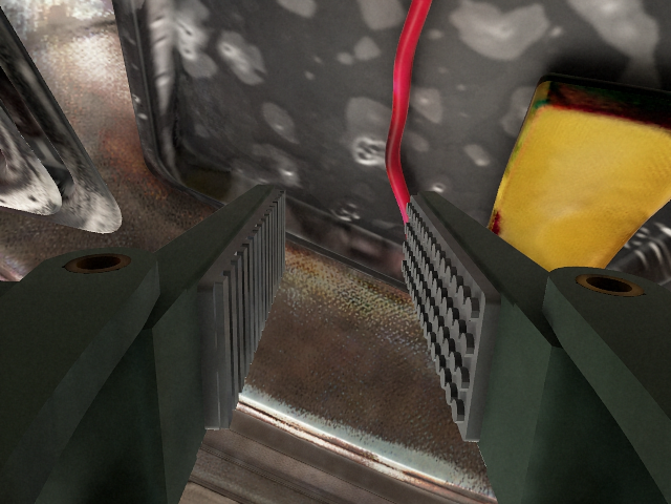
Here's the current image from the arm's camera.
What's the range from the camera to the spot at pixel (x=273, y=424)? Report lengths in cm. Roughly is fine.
Approx. 29 centimeters
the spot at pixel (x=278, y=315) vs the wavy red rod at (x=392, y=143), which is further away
The spot at pixel (x=278, y=315)
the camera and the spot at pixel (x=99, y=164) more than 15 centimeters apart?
Yes
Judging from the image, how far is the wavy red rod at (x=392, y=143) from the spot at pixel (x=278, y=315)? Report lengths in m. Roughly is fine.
Approx. 0.15 meters
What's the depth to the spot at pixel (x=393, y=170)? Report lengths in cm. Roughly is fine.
Approx. 22 centimeters
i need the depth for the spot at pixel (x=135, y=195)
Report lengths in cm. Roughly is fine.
Approx. 29 centimeters
